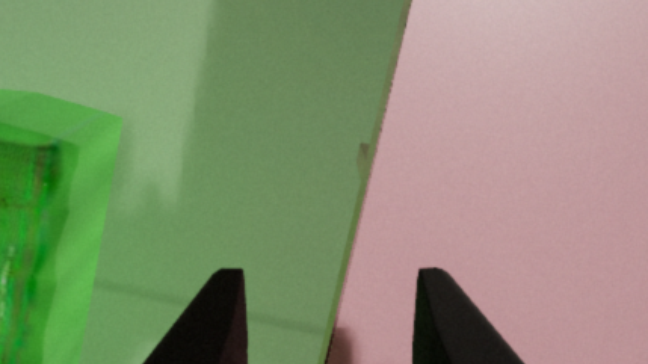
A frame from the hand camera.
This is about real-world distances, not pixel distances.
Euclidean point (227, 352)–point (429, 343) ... 2.1 cm
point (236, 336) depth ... 11.3 cm
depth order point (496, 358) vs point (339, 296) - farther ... Point (339, 296)
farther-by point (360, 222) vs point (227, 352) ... 12.7 cm
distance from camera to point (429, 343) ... 11.1 cm
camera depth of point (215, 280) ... 12.0 cm
